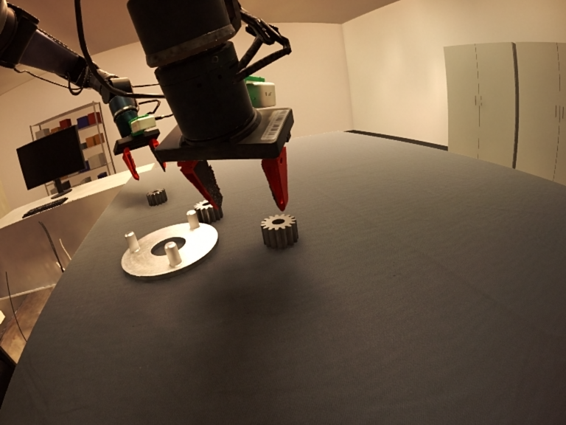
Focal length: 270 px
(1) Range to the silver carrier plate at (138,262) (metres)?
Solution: 0.307 metres
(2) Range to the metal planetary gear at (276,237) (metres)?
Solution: 0.307 metres
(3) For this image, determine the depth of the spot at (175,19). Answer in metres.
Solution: 0.118 metres
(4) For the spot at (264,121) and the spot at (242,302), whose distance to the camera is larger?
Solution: the spot at (242,302)
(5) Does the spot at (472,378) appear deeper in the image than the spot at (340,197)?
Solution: no
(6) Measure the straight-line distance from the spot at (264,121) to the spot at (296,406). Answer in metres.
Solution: 0.194 metres
